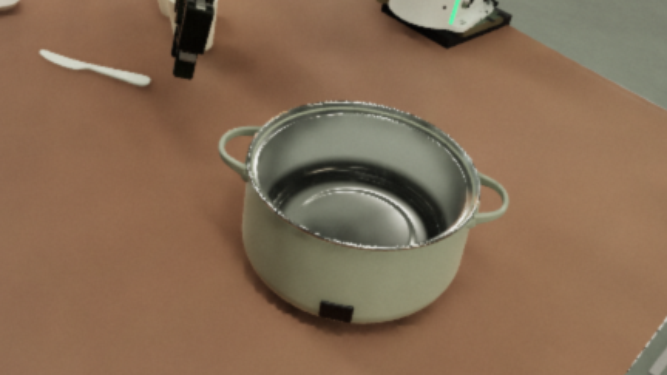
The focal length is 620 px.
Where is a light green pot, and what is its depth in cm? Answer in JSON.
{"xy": [343, 247], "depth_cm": 56.7}
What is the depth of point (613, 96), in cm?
114.8
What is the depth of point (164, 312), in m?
0.629
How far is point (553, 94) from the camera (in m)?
1.111
